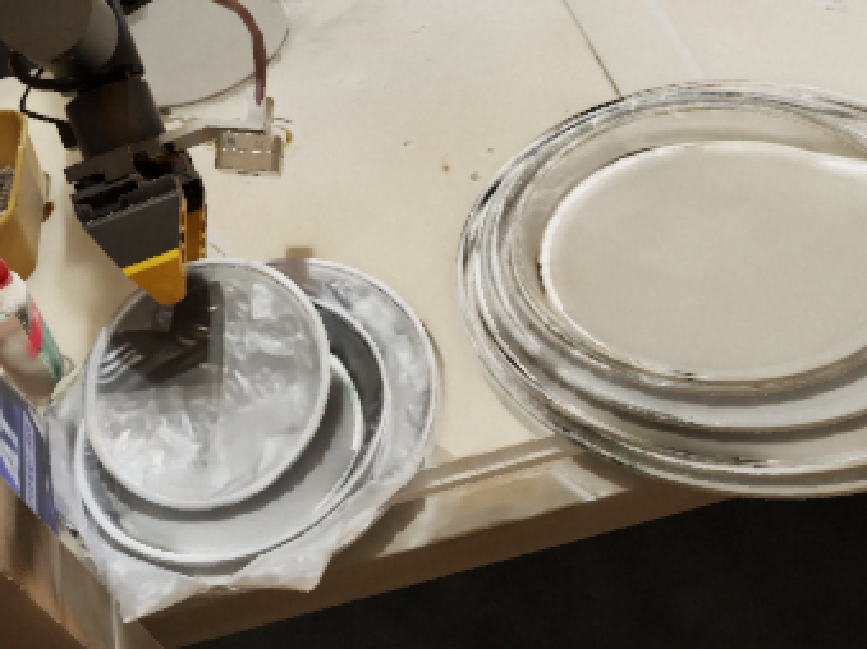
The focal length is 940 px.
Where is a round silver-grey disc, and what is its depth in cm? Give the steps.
Pixel: (259, 366)
Endpoints: (113, 477), (301, 290)
Apparent span = √((301 − 113)² + (477 − 290)²) = 265 px
True span ≈ 16.6 cm
Depth = focal length × true span / apparent span = 940 × 16.6 / 265 = 58.9 cm
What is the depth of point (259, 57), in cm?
61.0
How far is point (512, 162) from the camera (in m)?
0.742
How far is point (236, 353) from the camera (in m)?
0.610
